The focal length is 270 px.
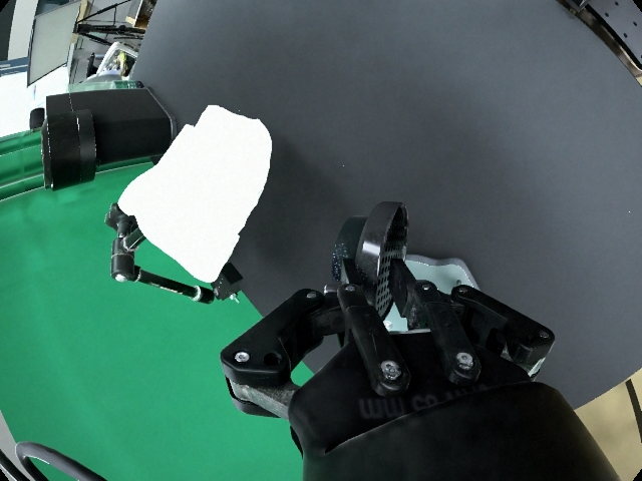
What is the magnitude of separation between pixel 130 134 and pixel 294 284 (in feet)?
1.459

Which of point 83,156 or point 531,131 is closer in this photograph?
point 531,131

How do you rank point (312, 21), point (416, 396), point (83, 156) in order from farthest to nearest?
point (83, 156), point (312, 21), point (416, 396)

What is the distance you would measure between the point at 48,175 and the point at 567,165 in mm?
740

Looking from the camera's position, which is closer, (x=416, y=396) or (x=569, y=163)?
(x=416, y=396)

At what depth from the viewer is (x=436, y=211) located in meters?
0.291

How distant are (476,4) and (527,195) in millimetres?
222

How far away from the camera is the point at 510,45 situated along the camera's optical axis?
0.183 m

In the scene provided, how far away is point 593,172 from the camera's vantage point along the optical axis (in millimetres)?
175

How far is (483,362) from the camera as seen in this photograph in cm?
7.6

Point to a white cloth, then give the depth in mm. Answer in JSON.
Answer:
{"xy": [205, 213], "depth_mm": 222}

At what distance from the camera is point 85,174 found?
0.360m

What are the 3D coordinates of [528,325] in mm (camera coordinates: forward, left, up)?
(88, -88, -36)

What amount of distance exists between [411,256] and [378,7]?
316 mm

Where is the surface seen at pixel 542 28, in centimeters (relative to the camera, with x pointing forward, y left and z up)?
(15.3, -23.3, 22.4)

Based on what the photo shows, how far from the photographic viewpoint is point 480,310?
4.24 inches

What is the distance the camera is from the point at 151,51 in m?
0.511

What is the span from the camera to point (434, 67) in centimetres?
23.8

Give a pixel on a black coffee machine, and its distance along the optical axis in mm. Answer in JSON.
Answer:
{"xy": [122, 134], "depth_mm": 410}
